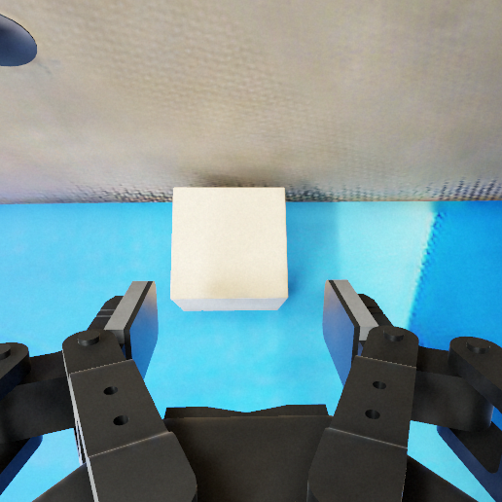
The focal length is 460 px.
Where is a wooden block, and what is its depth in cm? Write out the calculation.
Pixel: (245, 260)
Endpoints: (171, 249), (286, 249)
Apparent span = 286 - 171 = 115 px
Real span ≈ 4.8 cm
Distance from the camera = focal length * real span / apparent span = 460 * 4.8 / 115 = 19.2 cm
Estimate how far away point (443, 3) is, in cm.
11.8
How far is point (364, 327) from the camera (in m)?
0.120
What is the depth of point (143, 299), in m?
0.135
